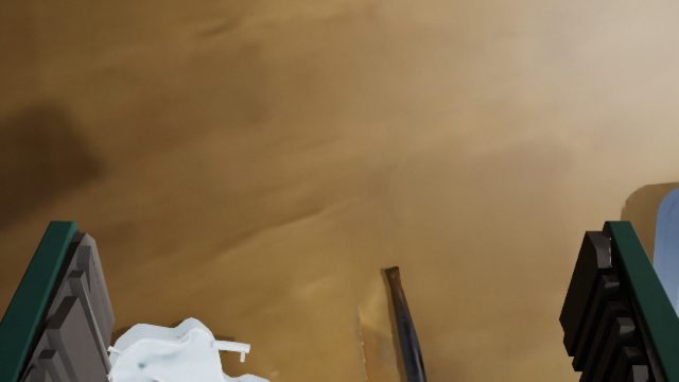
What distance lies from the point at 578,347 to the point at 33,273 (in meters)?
0.09

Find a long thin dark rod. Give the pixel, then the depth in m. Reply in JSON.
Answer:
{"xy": [408, 340], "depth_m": 0.264}

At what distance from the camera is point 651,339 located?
0.10 metres

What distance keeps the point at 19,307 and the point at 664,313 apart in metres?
0.09

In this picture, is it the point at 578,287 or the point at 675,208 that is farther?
the point at 675,208

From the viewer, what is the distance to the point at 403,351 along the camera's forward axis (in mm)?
267

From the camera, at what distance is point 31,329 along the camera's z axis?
4.16 inches

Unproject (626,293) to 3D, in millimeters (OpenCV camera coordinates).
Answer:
(42, 15, 111)

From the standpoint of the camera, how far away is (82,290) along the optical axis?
115 mm

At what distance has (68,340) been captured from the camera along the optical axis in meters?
0.11

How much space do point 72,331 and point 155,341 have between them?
0.446 ft

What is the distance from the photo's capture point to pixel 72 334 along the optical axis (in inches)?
4.34

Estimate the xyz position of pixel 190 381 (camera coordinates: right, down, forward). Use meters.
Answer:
(-0.049, 0.062, 0.245)

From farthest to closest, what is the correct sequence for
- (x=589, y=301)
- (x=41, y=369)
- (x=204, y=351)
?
1. (x=204, y=351)
2. (x=589, y=301)
3. (x=41, y=369)

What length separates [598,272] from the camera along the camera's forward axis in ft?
0.38

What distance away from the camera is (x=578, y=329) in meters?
0.13

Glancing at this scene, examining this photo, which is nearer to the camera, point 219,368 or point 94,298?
point 94,298

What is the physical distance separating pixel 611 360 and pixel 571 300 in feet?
0.07
